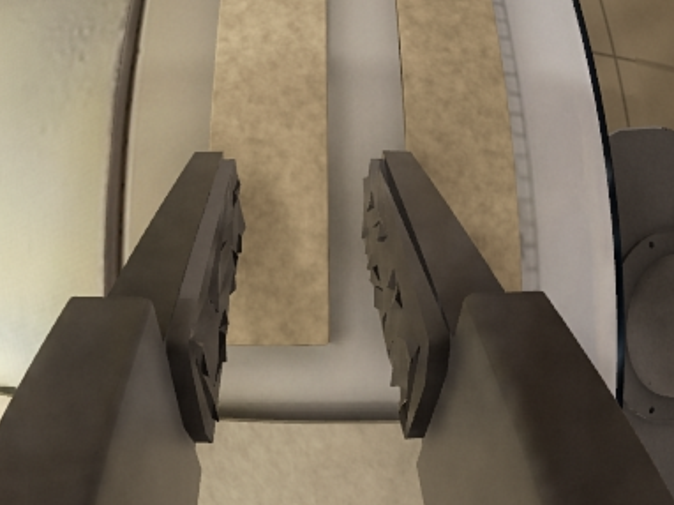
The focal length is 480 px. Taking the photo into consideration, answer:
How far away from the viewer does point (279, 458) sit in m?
0.086

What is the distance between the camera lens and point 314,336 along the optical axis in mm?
92

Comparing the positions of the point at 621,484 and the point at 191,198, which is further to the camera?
the point at 191,198

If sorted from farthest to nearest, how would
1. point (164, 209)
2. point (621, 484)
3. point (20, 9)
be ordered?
point (20, 9) → point (164, 209) → point (621, 484)

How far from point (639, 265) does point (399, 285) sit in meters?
0.595

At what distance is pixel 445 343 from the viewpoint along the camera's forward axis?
0.131 feet

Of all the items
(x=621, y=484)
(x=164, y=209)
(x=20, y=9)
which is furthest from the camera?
(x=20, y=9)

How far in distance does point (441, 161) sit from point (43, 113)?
90 mm

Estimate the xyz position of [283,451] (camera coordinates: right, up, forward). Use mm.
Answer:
(-10, -37, 86)

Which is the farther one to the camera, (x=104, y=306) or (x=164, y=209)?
(x=164, y=209)

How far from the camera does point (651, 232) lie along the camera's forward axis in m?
0.535

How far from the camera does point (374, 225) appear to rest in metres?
0.063

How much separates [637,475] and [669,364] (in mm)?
552

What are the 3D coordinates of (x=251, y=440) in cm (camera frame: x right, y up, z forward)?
(-1.6, -3.5, 8.6)

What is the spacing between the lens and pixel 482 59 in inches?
3.93

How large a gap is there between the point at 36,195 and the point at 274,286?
0.189 feet

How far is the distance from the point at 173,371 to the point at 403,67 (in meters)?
0.082

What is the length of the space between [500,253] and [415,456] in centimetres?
4.4

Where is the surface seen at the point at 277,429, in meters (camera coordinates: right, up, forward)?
(-0.011, -0.033, 0.087)

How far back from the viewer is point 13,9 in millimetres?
96

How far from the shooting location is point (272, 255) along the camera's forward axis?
9.2cm

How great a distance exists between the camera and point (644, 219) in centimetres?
53.6

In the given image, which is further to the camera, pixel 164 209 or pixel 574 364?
pixel 164 209
